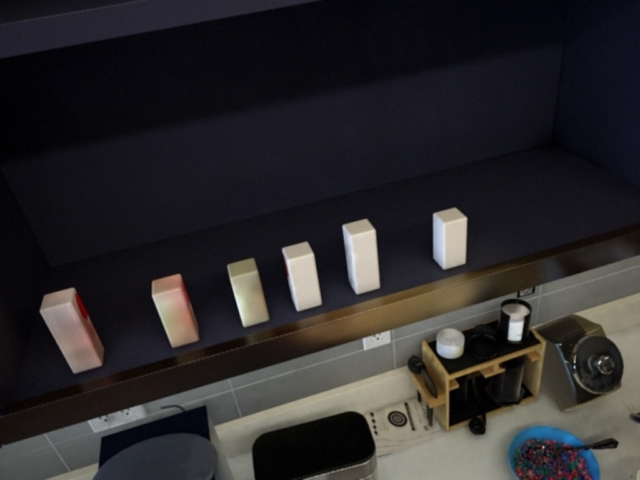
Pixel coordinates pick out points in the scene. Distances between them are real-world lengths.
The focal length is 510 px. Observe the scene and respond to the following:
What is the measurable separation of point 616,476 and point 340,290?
2.713 feet

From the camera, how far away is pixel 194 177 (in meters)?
0.858

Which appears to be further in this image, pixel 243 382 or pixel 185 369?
pixel 243 382

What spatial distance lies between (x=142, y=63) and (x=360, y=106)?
0.358 metres

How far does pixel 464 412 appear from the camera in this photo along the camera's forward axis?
4.081 feet

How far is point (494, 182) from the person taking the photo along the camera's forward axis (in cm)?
91.8

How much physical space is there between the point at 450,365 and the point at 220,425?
0.554m

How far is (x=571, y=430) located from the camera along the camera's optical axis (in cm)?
118.0

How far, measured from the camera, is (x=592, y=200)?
2.716 ft

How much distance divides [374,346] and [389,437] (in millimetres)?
230

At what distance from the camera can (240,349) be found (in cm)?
63.9

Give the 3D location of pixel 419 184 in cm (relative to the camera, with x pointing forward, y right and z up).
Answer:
(94.8, 18.7, 10.4)

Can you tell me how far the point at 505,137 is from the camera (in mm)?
991

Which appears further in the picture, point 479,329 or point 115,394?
point 479,329

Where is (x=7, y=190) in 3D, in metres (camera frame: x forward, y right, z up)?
(0.770, -0.477, 0.076)

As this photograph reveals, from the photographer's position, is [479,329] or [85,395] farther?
[479,329]

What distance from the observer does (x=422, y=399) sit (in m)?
1.301
